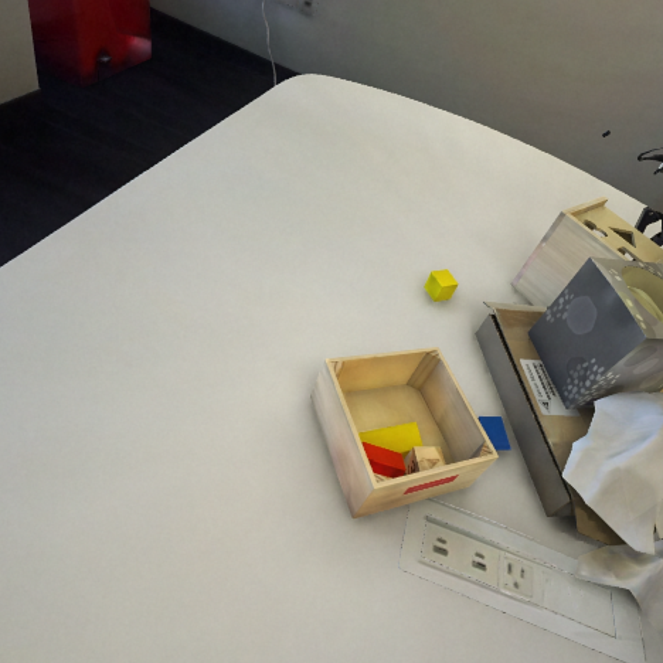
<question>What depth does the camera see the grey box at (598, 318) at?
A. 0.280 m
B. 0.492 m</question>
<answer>B</answer>
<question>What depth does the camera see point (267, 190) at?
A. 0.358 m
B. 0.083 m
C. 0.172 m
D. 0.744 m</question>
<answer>D</answer>
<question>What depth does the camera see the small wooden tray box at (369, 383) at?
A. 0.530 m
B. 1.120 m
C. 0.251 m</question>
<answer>A</answer>
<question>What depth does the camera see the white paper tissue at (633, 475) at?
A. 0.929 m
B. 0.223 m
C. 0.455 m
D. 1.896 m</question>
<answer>C</answer>
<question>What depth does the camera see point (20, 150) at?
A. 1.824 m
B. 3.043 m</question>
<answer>A</answer>
